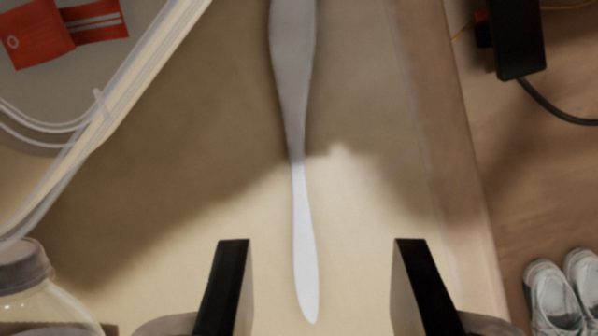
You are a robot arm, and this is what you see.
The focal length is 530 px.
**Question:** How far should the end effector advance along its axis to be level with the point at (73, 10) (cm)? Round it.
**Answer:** 10cm.

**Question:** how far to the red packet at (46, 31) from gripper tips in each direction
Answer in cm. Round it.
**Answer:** Left: 10cm, up: 5cm and forward: 10cm.

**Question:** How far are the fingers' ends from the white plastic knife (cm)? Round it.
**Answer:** 10cm.

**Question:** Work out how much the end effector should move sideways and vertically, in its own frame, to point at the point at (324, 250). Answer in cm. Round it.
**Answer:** Right: 1cm and down: 5cm.

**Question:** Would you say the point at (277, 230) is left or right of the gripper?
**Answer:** Left.

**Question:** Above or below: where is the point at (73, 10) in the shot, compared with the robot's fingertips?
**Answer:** Above.

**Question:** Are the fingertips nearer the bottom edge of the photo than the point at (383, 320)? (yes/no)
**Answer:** No.

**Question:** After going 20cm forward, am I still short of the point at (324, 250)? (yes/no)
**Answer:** No.

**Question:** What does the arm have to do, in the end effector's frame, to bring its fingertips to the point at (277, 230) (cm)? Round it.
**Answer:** Left: 1cm, down: 4cm and forward: 10cm.

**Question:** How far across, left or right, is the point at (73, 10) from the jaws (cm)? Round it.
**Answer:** Left: 9cm.

